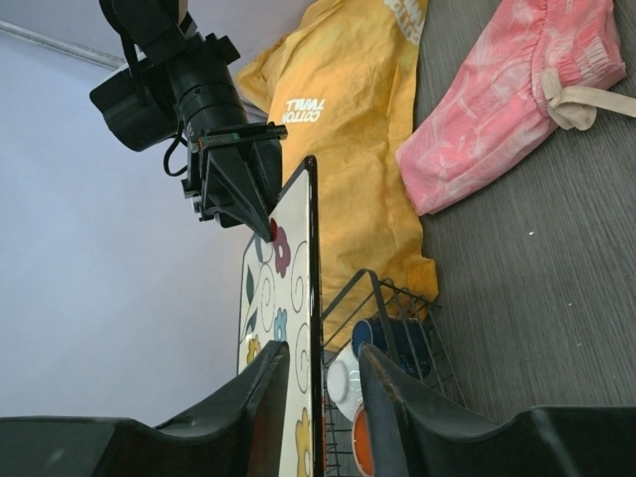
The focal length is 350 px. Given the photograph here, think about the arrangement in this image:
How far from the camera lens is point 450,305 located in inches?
17.68

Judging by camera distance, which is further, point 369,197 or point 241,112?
point 369,197

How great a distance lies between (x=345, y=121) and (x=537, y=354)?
0.440 meters

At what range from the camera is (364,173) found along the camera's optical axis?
22.13 inches

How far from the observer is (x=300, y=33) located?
2.239 ft

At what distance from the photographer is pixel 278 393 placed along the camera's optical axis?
11.5 cm

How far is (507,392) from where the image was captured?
1.171 ft

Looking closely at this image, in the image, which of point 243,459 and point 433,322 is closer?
point 243,459

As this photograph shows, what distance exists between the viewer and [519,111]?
0.362 m

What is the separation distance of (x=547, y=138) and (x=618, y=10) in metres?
0.123

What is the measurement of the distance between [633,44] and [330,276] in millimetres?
407

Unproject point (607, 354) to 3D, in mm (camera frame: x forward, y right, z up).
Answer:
(286, 235, -95)

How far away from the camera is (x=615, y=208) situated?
30.2cm

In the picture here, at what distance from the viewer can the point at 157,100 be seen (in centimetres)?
32.7

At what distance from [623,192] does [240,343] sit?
362mm

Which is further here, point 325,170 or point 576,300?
point 325,170

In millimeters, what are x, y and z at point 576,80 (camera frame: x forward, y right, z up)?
(315, 232, 142)
